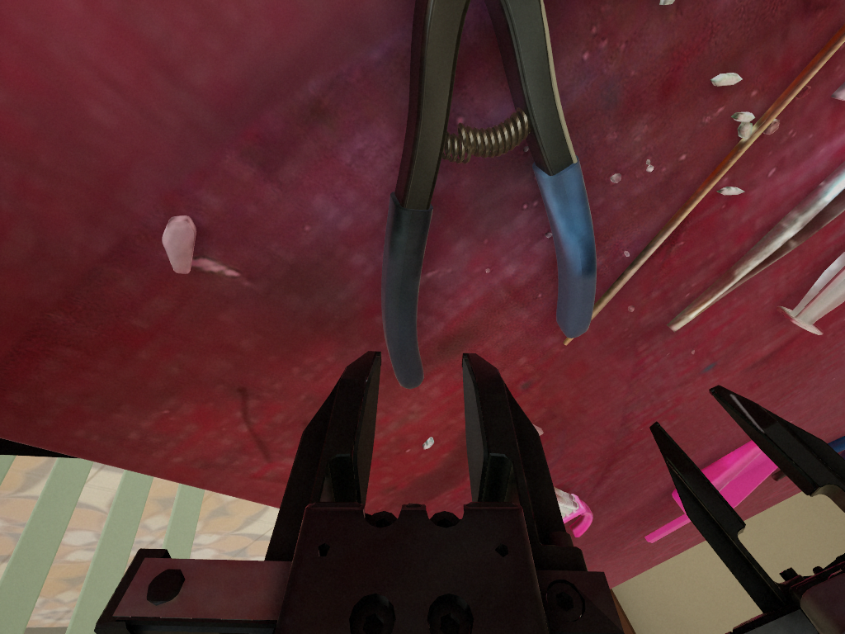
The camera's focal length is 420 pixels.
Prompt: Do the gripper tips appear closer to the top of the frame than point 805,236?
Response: no

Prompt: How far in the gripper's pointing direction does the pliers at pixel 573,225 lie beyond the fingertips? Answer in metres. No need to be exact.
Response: approx. 0.02m

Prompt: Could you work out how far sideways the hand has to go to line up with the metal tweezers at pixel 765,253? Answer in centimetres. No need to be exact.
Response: 16cm right

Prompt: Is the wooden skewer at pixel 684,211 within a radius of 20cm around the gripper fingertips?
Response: yes

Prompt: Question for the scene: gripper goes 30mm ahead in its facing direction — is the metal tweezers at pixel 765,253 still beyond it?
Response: yes

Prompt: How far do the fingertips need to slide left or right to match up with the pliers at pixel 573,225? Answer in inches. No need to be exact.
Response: 2in right

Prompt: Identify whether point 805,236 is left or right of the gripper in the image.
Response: right

